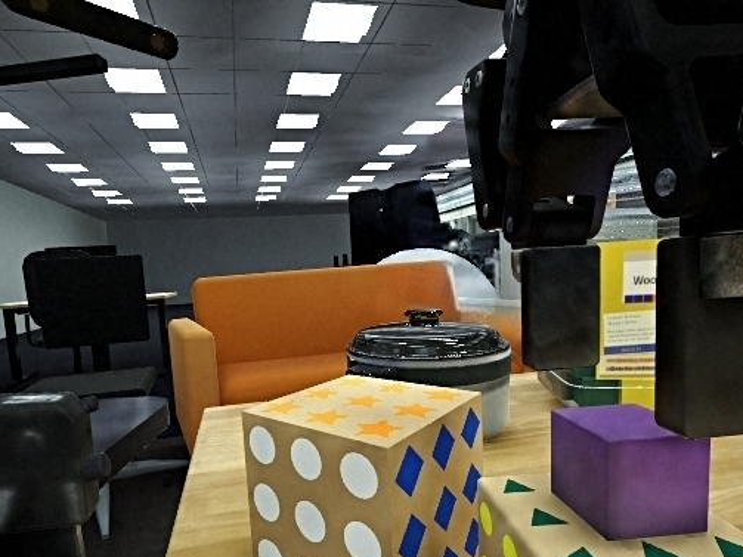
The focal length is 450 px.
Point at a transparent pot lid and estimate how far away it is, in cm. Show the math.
Position in the image: (375, 340)
Edge pixels: (356, 335), (500, 335)
Apparent span = 500 - 356 = 144 px
Physical span ≈ 10.5 cm
Depth = focal length · physical span / apparent span = 450 · 10.5 / 144 = 32.8 cm
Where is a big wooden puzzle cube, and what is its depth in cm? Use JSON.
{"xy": [405, 522], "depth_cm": 14.3}
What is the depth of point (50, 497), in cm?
15.5
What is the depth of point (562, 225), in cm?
13.6
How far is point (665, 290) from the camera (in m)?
0.085
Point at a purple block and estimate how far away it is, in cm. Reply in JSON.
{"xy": [613, 452], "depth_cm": 10.7}
